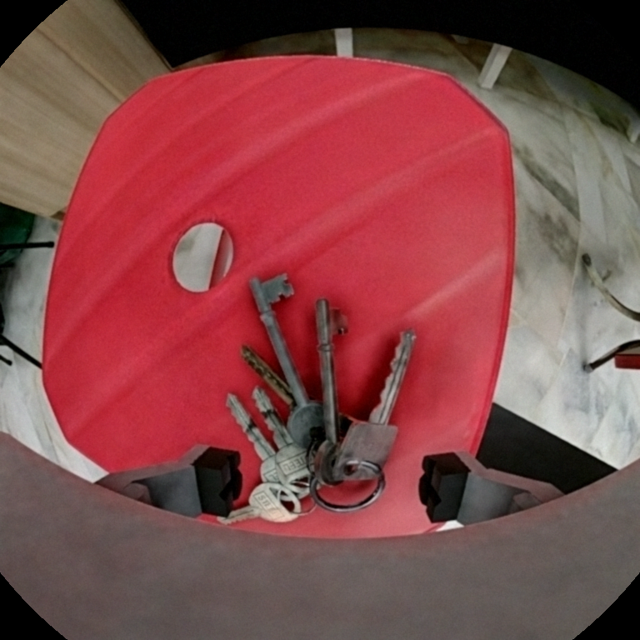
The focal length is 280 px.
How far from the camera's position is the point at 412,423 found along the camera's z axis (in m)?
0.103

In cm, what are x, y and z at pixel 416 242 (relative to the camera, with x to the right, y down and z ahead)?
(3.8, -3.1, 10.5)

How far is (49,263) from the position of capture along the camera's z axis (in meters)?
0.665

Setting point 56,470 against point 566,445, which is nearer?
point 56,470

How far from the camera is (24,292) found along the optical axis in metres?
0.687

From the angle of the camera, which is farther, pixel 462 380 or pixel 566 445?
pixel 566 445

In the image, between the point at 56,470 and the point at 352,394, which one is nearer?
the point at 56,470

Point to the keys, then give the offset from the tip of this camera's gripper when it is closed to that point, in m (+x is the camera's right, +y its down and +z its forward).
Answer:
[332, 450], offset (0.001, -0.005, 0.008)

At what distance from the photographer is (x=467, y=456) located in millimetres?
72

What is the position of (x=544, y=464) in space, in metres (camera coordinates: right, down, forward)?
(0.273, 0.176, 0.232)

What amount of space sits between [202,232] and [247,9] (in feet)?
1.644

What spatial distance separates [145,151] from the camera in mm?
121

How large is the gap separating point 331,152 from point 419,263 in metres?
0.062

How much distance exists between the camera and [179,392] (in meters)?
0.114

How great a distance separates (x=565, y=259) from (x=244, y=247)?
0.754 m

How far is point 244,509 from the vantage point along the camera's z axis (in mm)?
106

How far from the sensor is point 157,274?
11.7 cm

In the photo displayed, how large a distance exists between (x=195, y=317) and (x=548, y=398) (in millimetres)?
734
